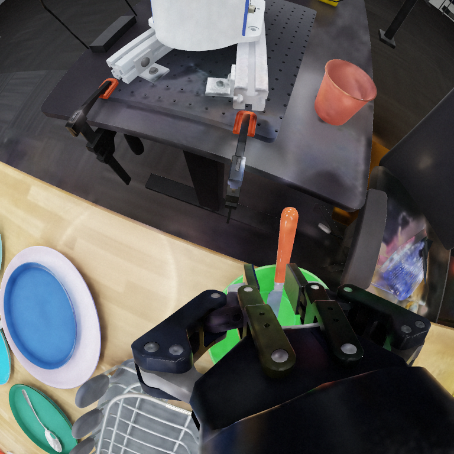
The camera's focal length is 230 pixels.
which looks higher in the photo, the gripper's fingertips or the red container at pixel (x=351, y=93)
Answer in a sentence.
The red container at pixel (x=351, y=93) is higher in the photo.
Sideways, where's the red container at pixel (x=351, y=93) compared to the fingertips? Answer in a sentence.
That's 16.1 cm to the right.
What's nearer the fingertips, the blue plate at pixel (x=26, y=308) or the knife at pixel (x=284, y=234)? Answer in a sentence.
The knife is closer.
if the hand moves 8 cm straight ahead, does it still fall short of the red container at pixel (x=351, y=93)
yes
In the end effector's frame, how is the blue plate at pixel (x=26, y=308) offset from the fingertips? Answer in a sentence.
The TCP reaches the blue plate at pixel (x=26, y=308) after a tool-frame translation of 38.7 cm to the left, 13.3 cm down and 8.9 cm forward.
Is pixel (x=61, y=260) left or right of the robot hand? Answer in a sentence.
I'm going with left.
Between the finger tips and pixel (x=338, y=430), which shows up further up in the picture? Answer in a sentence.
In the picture, the finger tips appear further up.
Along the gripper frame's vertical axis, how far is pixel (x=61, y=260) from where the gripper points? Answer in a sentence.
The up/down move of the end effector in its own frame that lines it up with pixel (x=61, y=260) is 4.5 cm down.
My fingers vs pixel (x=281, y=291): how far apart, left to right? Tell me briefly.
Best guess: 3.2 cm to the right.
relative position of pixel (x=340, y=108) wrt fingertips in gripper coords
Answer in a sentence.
12.4 cm to the right, 17.1 cm up and 13.9 cm forward to get there.
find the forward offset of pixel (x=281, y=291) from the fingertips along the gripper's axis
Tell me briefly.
Still 7.8 cm.
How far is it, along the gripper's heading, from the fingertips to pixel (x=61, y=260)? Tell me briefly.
11.9 cm.
